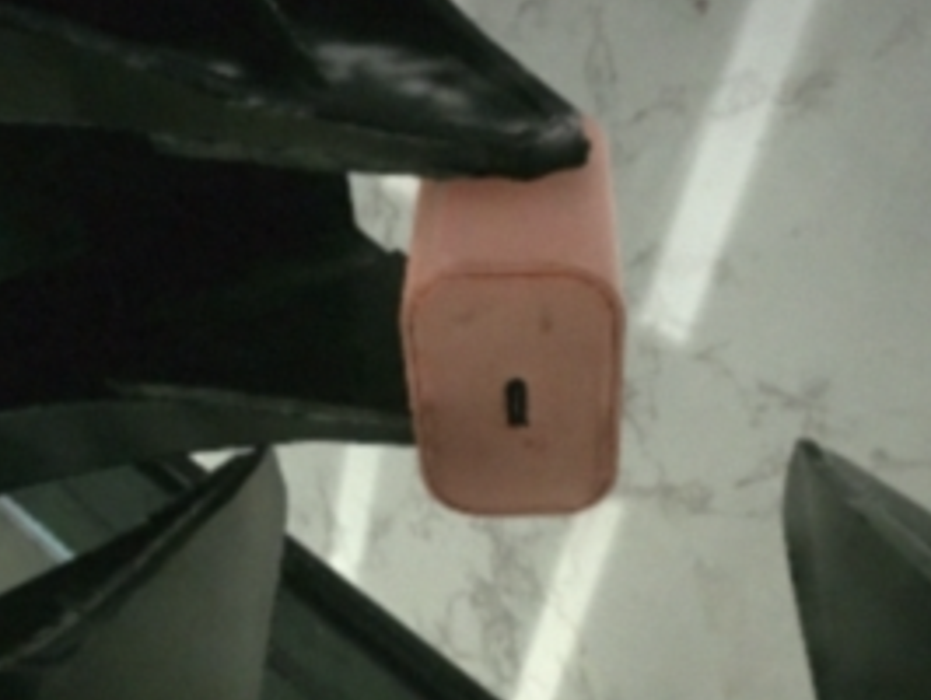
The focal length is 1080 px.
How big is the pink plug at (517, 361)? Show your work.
Physical size ~ 4.7 cm
Edges: (498, 178), (534, 517)
Size in the image = sqrt((534 - 498)**2 + (517 - 178)**2) = 341 px
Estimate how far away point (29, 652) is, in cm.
8.6
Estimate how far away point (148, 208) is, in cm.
19.8
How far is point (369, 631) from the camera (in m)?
0.564
